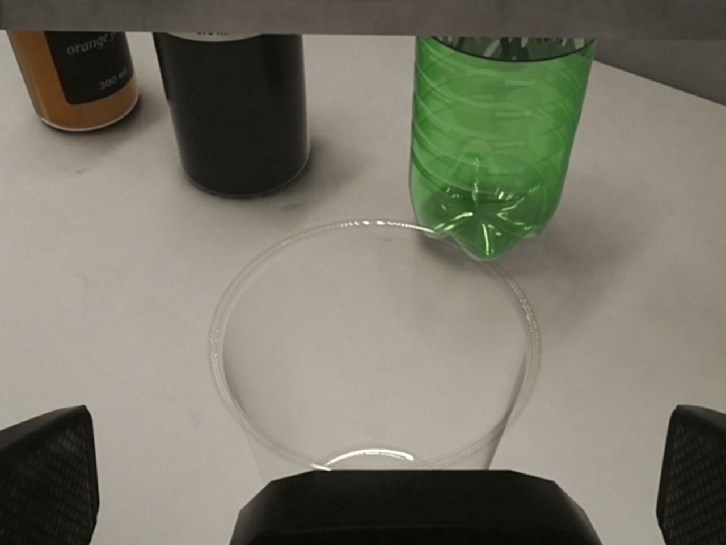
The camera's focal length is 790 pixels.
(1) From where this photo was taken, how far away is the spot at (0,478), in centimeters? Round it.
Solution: 10 cm
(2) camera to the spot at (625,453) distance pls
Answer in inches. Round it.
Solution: 10 in
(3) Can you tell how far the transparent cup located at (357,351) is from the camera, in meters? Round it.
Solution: 0.23 m
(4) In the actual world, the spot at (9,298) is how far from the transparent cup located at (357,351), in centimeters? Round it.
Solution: 16 cm
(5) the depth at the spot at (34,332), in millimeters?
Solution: 296 mm
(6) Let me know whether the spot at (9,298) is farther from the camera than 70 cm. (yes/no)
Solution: No
